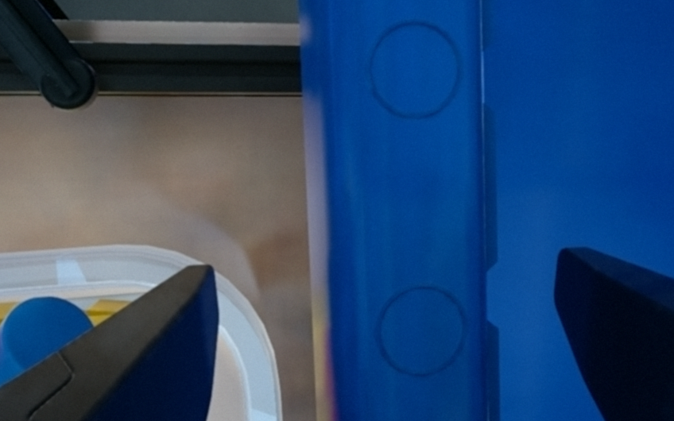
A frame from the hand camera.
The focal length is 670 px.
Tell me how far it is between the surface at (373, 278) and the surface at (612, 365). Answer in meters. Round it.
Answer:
0.04 m
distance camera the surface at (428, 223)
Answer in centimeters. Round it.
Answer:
Its depth is about 8 cm.
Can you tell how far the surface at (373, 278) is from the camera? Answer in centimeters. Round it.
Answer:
8 cm or so.
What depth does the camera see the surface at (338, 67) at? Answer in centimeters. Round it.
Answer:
I'd estimate 8 cm.
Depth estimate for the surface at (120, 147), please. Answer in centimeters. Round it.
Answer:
Estimated at 29 cm.
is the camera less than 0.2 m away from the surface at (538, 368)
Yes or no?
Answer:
No.
